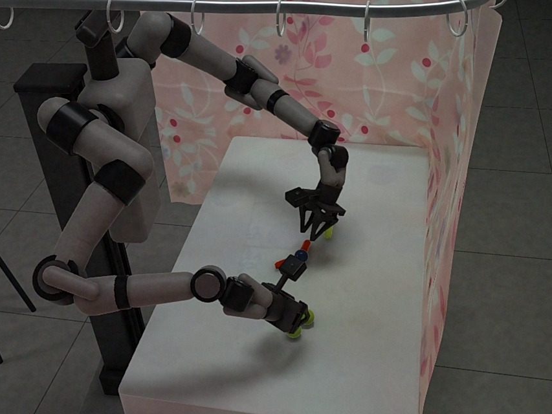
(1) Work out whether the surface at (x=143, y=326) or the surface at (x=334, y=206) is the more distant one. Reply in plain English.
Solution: Looks like the surface at (x=143, y=326).
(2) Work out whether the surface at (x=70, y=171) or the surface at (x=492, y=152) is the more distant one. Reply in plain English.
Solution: Looks like the surface at (x=492, y=152).
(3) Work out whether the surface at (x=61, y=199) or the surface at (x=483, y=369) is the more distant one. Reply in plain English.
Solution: Looks like the surface at (x=483, y=369).
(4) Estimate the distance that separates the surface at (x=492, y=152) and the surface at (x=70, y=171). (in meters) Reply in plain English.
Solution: Close to 2.32 m.
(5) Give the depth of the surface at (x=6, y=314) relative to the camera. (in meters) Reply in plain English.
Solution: The surface at (x=6, y=314) sits about 2.56 m away.
